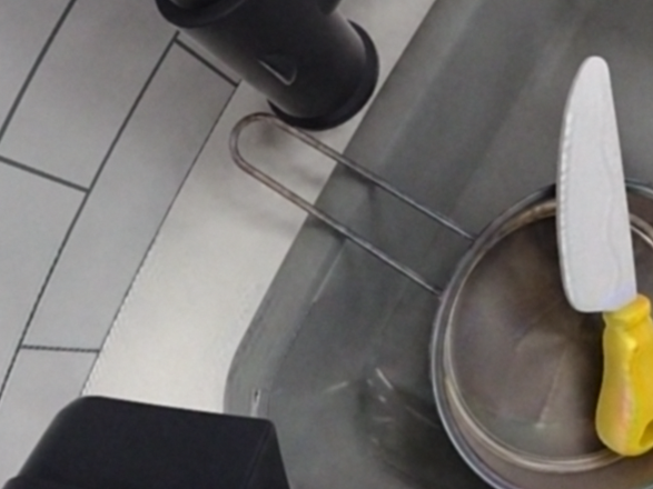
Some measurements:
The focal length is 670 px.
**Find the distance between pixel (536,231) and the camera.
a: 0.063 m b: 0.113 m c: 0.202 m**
c

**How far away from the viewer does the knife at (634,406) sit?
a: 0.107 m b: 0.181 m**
b

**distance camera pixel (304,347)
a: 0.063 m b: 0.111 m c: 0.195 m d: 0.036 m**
c

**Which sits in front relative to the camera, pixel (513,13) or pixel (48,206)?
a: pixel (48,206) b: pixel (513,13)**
a

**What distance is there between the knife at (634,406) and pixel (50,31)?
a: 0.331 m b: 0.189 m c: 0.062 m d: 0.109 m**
b

